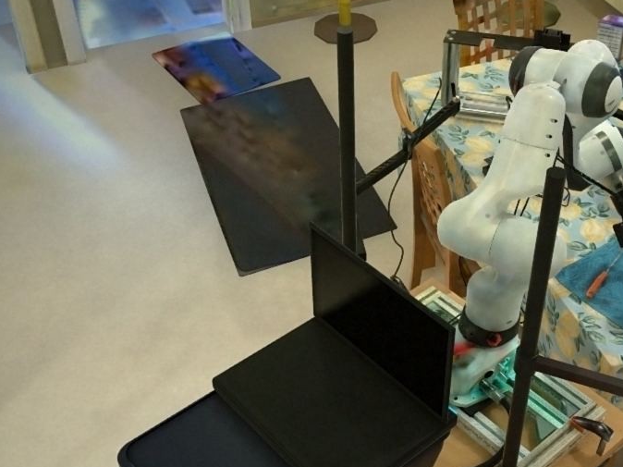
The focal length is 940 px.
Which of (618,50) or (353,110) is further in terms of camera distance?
(618,50)

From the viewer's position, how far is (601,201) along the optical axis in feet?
8.568

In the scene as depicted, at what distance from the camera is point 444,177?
8.538ft

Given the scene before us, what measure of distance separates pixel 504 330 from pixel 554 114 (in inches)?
17.96

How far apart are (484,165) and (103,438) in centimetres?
147.7

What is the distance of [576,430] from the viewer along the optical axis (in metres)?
1.864

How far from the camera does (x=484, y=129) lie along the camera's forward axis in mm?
2911

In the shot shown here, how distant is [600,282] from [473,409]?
2.070ft

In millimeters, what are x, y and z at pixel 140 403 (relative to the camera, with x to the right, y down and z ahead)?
(-566, 562, 3125)

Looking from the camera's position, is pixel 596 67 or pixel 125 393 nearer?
pixel 596 67

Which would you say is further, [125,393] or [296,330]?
[125,393]

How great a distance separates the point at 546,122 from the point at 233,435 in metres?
0.800

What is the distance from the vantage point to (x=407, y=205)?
3856 mm

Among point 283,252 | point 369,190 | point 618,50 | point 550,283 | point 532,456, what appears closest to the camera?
point 532,456

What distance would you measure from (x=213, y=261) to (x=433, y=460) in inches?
80.92

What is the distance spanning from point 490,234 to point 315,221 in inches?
81.50

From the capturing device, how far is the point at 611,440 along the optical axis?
6.190 feet

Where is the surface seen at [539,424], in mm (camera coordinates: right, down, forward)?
(462, 388, 1884)

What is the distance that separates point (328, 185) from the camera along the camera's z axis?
13.065ft

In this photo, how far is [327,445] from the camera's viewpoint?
1.627 m

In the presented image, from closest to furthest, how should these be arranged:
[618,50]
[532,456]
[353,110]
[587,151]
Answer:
1. [353,110]
2. [532,456]
3. [587,151]
4. [618,50]

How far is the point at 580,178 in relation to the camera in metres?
2.093

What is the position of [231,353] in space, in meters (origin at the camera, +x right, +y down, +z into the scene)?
(-0.277, 0.417, 3.275)
